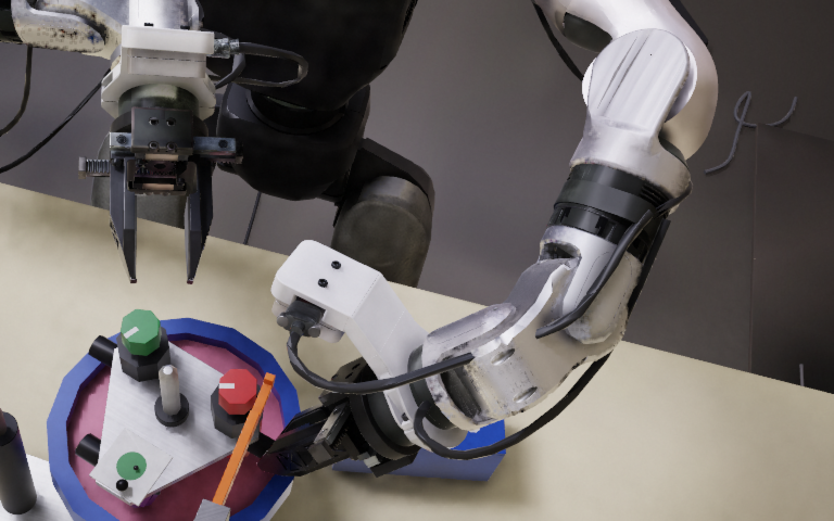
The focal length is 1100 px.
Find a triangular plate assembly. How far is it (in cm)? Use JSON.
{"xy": [174, 409], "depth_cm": 64.2}
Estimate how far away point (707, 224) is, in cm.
200.2
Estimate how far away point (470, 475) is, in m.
0.805
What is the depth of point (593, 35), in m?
0.672
